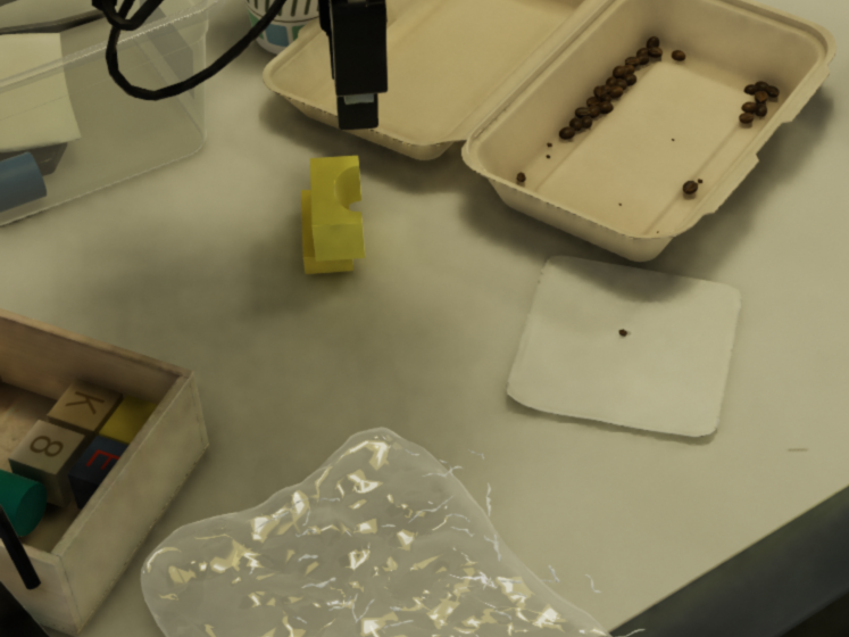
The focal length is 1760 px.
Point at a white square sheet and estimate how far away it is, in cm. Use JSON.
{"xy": [568, 380], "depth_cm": 99.8}
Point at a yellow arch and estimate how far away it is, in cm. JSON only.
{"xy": [327, 209], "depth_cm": 102.6}
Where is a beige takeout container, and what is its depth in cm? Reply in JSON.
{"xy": [527, 52], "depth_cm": 119.1}
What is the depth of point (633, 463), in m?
0.96
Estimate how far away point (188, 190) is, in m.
1.10
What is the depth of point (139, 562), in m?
0.91
